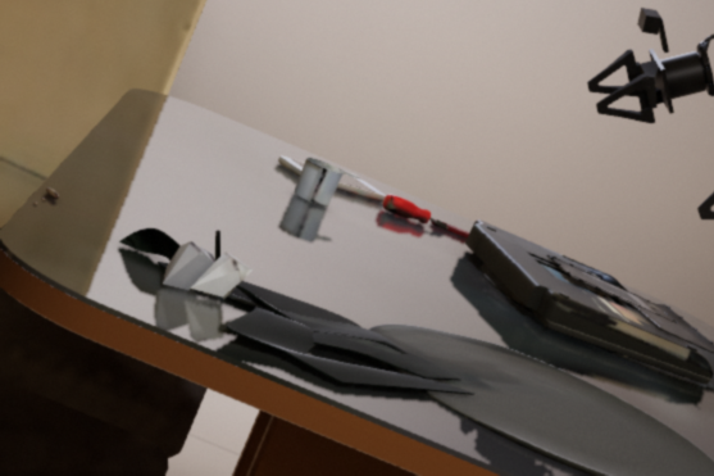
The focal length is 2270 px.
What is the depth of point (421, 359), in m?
2.171
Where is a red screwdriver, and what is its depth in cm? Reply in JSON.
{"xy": [410, 211], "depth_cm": 297.1}
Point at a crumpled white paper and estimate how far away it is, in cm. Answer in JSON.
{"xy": [207, 279], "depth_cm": 208.2}
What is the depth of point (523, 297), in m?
2.665
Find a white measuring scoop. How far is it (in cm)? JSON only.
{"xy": [315, 190], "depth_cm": 279.3}
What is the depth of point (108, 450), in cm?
251.5
